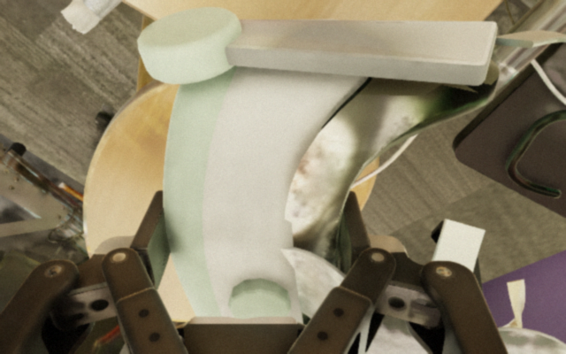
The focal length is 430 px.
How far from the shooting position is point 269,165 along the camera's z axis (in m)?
0.15

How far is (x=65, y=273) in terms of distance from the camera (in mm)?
132

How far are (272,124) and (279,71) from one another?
0.02 m

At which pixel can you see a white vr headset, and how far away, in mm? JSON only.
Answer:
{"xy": [260, 202], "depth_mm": 154}

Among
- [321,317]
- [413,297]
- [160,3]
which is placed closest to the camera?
[321,317]

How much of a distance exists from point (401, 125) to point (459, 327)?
0.06 m

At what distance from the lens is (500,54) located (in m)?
0.28

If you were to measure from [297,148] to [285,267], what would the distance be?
52 millimetres

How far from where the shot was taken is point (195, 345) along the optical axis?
11.4 centimetres

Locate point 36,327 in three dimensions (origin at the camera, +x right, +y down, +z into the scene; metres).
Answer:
(-0.068, 0.042, 0.118)

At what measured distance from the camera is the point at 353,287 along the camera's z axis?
5.04 inches

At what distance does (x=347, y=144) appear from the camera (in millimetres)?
139

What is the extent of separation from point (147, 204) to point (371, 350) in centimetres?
38.0

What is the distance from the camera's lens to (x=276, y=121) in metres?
0.14

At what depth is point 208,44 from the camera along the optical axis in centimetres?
12.7

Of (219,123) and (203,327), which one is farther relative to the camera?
(219,123)

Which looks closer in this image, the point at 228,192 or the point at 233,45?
the point at 233,45

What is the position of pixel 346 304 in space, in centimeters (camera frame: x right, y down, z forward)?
(1.7, 3.5, 11.7)
